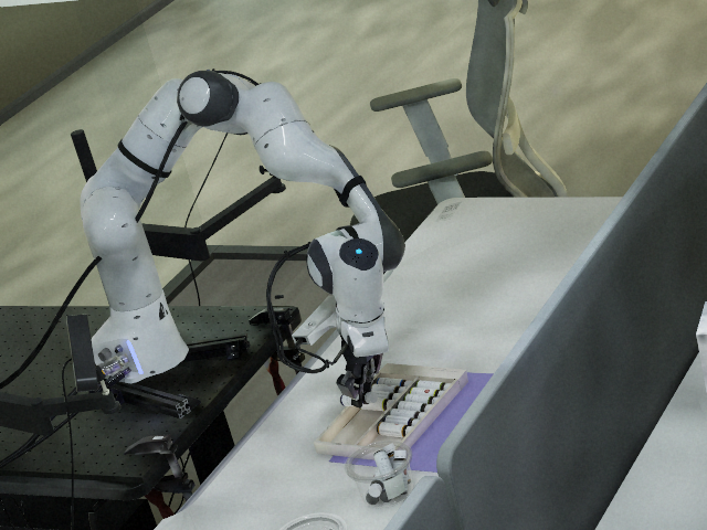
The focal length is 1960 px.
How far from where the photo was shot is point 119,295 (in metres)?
3.848

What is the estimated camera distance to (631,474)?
3384 millimetres

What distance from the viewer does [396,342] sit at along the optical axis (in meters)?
4.005

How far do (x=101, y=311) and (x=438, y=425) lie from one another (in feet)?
3.333

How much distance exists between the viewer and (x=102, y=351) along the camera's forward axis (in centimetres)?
392.0

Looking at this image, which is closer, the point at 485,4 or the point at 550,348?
the point at 550,348

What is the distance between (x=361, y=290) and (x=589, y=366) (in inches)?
17.81

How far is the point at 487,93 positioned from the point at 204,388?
5.412ft

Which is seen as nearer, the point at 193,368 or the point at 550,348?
the point at 550,348

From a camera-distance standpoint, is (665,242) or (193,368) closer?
(665,242)

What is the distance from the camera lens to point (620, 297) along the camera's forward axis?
3.361 m

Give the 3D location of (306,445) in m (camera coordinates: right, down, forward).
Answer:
(-0.089, 0.343, 3.727)

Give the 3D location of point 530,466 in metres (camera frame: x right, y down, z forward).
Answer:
(0.276, 0.313, 3.051)

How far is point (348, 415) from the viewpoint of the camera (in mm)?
3761

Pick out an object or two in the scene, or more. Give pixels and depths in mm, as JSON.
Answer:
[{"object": "chair", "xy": [525, 183], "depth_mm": 5099}, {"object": "clear plastic bowl", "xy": [357, 469], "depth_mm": 3522}, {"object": "light wooden tray", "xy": [336, 440], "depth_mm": 3714}]

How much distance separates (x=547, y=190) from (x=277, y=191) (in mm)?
1220

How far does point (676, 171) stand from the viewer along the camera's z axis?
3.588 metres

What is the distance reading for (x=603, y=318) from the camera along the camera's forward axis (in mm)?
3298
